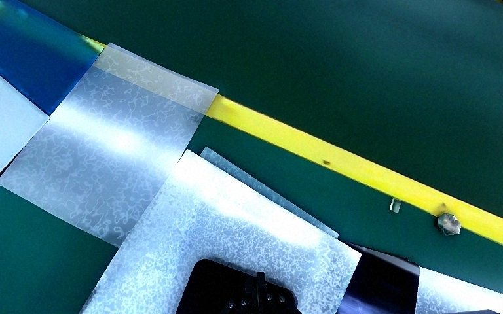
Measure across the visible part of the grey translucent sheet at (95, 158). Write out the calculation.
Real span ≈ 25.5 cm
Edges: (57, 217), (159, 65)
Span in the image = √((159 − 57)² + (217 − 65)²) = 183 px
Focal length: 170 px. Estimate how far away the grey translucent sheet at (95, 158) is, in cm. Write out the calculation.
Distance = focal length × real span / span in the image = 170 × 25.5 / 183 = 23.7 cm
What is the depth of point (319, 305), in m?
0.202
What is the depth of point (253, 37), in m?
0.286
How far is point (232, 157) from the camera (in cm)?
25.2
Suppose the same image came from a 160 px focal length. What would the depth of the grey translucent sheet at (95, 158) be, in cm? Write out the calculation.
Distance = focal length × real span / span in the image = 160 × 25.5 / 183 = 22.3 cm
